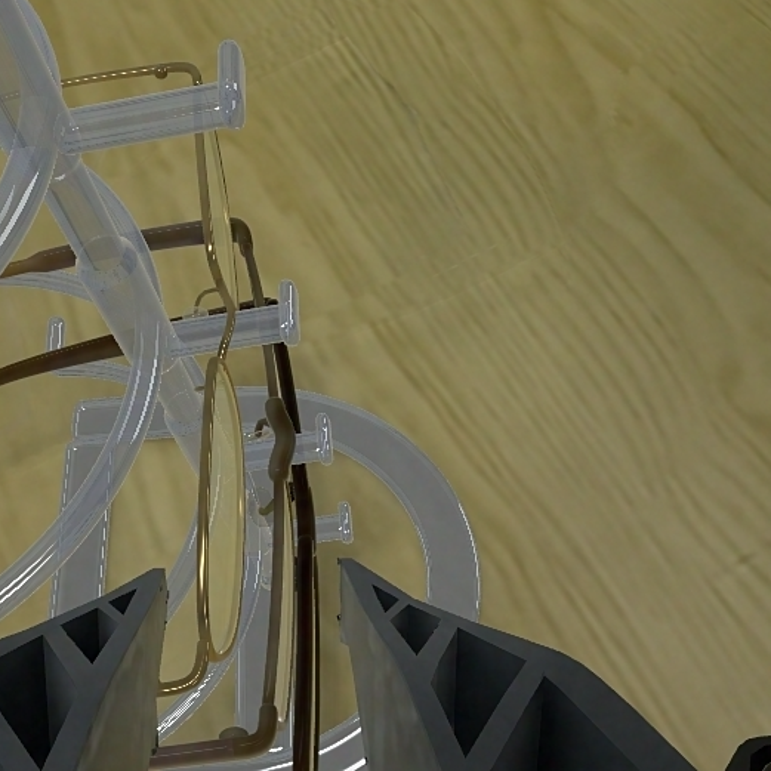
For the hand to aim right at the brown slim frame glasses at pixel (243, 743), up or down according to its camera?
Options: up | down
down
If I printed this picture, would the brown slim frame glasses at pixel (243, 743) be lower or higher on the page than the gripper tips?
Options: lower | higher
lower
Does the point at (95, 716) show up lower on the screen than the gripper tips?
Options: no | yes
yes
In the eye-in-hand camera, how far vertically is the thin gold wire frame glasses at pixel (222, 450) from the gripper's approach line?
Up 7 mm
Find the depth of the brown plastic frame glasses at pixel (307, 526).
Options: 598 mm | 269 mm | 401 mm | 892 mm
269 mm
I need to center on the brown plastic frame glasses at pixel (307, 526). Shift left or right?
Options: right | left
right
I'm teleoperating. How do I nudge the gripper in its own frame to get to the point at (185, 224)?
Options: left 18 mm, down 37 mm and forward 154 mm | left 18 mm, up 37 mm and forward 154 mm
left 18 mm, up 37 mm and forward 154 mm
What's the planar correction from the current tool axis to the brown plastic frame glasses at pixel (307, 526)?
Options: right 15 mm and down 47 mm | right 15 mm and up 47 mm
right 15 mm and down 47 mm
